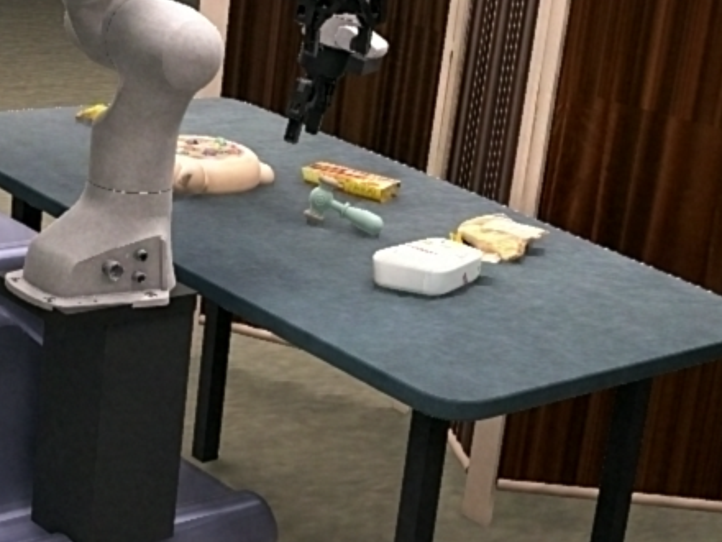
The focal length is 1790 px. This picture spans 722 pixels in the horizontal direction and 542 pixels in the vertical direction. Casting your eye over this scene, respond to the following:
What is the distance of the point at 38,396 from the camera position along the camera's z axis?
99.53 inches

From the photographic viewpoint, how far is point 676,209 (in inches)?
130.70

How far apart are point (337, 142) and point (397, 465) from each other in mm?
770

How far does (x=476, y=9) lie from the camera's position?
3688 mm

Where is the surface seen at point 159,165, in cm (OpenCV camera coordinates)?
(-25.7, -13.6, 232.9)

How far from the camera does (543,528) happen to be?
3.54 meters

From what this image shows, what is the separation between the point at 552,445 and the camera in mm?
3470

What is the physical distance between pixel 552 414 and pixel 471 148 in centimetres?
58.5

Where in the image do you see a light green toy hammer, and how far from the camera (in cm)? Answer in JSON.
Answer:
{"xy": [366, 220], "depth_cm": 280.4}

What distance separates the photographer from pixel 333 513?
3502 mm

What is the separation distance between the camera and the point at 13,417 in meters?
2.51

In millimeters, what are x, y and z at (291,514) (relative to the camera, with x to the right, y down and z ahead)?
(-134, 470, 3475)

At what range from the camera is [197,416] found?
11.954ft

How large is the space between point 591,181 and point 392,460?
81.5 cm
